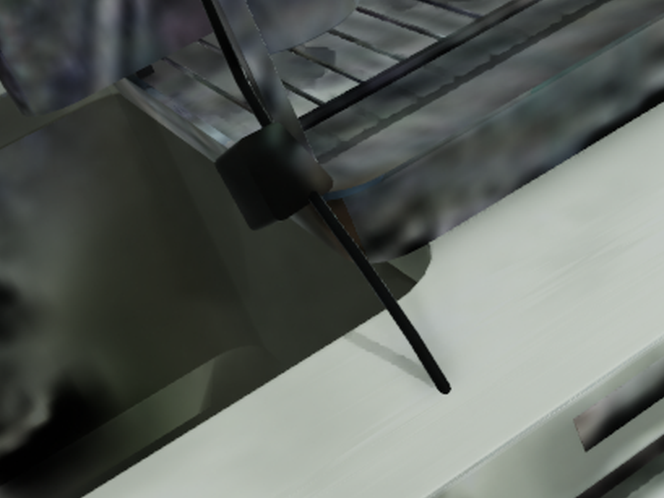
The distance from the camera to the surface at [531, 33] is 544 millimeters.
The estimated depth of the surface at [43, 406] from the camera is 894 millimeters.
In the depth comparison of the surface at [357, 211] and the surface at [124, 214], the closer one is the surface at [357, 211].
